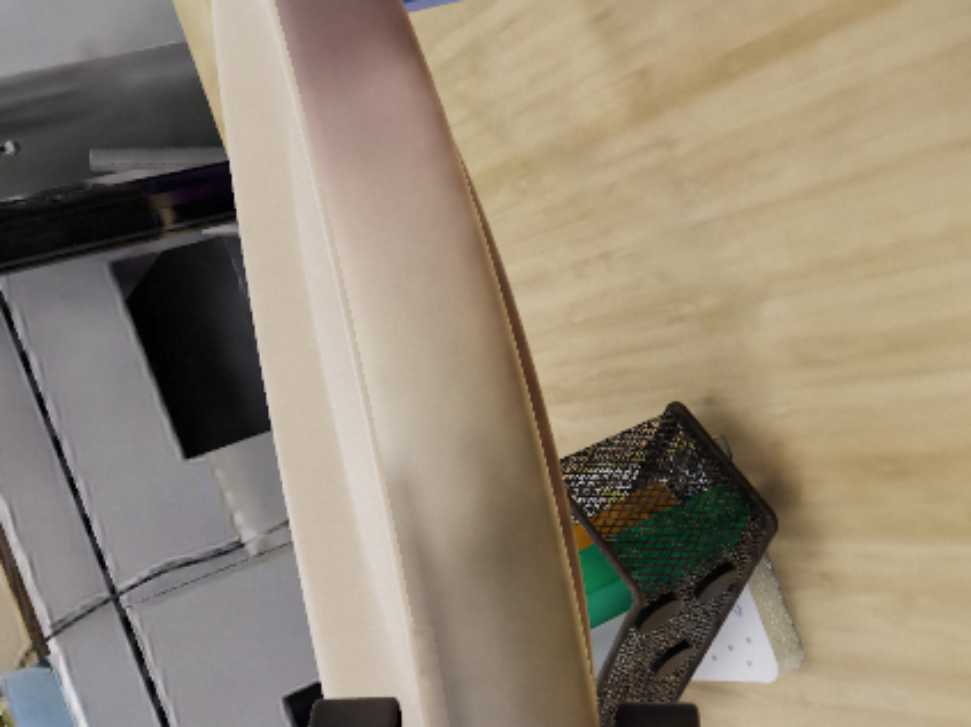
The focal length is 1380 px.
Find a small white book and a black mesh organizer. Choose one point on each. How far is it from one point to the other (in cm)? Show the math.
Small white book: at (774, 652), depth ~ 48.1 cm
Black mesh organizer: at (669, 666), depth ~ 49.3 cm
Offset in the image plane ~ 3.7 cm
Depth offset = 49.3 - 48.1 = 1.2 cm
Distance = sqrt(offset in the image plane**2 + depth offset**2) = sqrt(3.7**2 + 1.2**2) = 3.9 cm
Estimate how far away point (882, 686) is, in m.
0.461
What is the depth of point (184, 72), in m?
1.328
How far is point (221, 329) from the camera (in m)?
1.415
